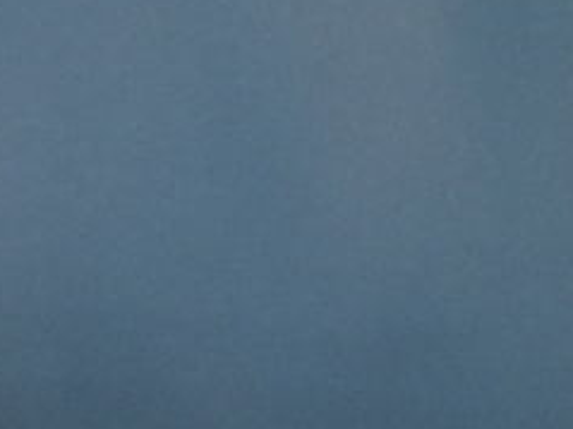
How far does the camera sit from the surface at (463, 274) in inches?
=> 1
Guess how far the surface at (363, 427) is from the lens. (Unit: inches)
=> 1
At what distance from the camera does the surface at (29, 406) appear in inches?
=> 1
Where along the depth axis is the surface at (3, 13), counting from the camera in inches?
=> 1
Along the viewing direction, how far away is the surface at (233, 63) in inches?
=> 1
